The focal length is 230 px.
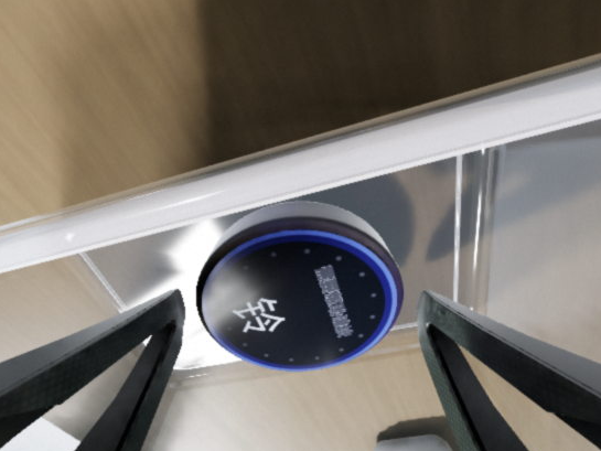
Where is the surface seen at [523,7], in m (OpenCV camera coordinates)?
(0.066, -0.064, 0.070)

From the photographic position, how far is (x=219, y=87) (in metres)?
0.077

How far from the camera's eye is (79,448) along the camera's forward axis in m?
0.060

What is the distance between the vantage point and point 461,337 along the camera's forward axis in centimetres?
6.8

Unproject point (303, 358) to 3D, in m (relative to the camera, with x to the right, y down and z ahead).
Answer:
(0.001, 0.058, 0.099)

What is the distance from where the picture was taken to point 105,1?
0.067 metres

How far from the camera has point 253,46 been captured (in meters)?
0.073

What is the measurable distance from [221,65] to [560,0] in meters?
0.103

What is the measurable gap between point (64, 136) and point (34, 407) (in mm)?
88

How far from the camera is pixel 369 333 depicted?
0.306ft

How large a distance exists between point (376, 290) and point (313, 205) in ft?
0.127

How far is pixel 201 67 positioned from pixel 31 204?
9.3 cm

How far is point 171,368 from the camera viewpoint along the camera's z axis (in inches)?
3.20

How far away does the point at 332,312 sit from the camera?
8.8 cm

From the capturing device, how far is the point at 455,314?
7.1cm

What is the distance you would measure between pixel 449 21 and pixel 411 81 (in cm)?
1.7

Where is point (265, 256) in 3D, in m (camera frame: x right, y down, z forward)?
(-0.012, 0.011, 0.078)

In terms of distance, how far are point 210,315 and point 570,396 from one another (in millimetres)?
96
